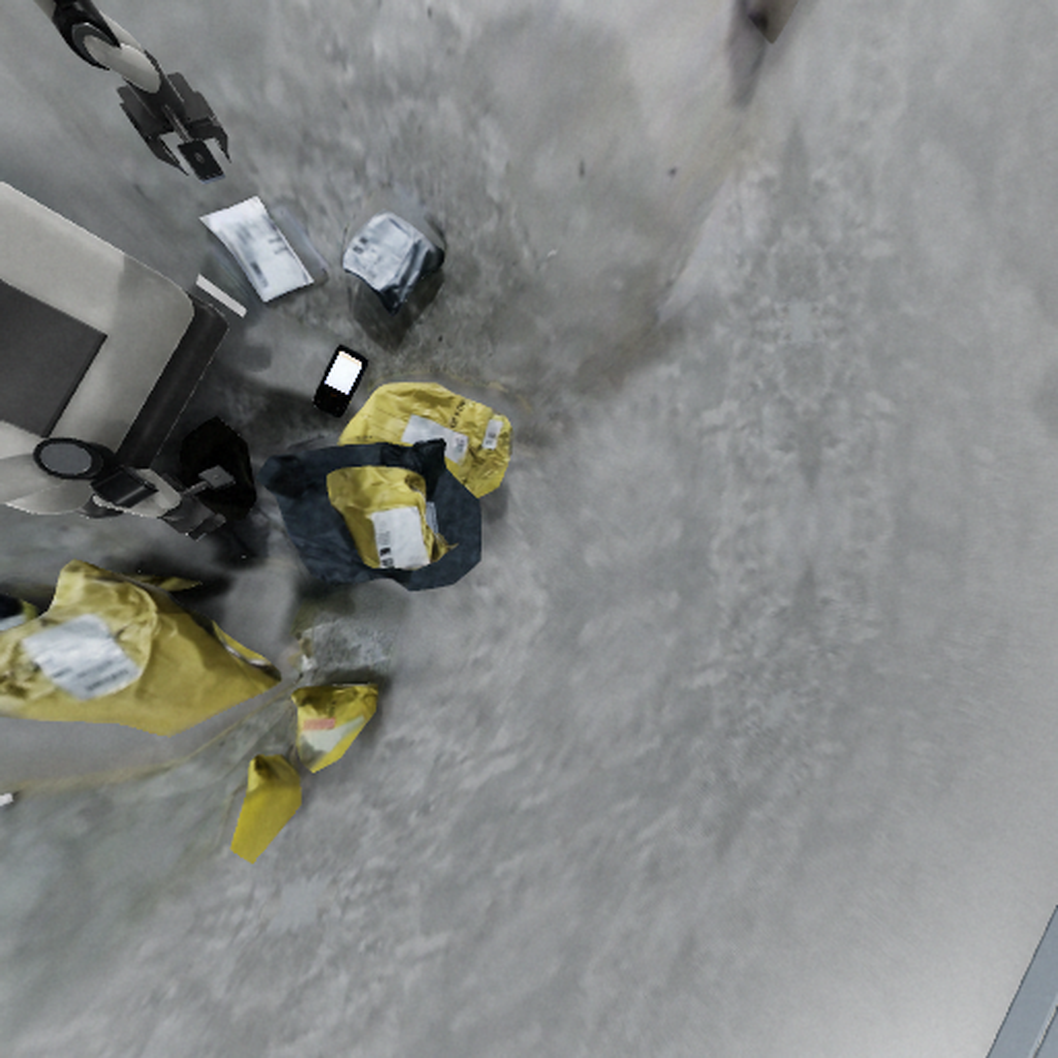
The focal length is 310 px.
The small white envelope parcel at pixel (253, 242) appears at a camera distance of 682 millimeters.
The width of the small white envelope parcel at pixel (253, 242) is 114 millimeters.
Along the camera's viewing axis, the black handheld scanner is 755 millimeters out.
Out of the yellow parcel at pixel (397, 513) and the small parcel at pixel (387, 265), the one further from the camera is the small parcel.
